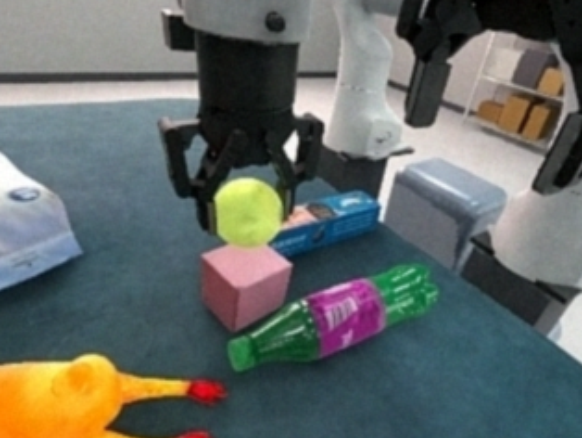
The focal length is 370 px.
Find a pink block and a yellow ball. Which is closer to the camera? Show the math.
Pink block: pixel (232, 296), depth ≈ 36.5 cm
Yellow ball: pixel (245, 214), depth ≈ 32.8 cm
Compare the depths: 32.8 < 36.5
Closer to the camera: yellow ball
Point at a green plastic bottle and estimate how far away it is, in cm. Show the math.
Pixel: (319, 334)
Edges: (332, 287), (352, 343)
Size in the image = √((352 - 332)² + (343 - 287)²) = 59 px
Real size ≈ 5.9 cm
Distance from the camera = focal length × real size / size in the image = 370 × 5.9 / 59 = 37.0 cm
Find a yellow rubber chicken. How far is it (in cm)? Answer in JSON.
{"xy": [39, 412], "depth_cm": 24.5}
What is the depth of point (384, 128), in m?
0.870
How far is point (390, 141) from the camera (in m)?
0.914
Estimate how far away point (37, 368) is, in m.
0.268
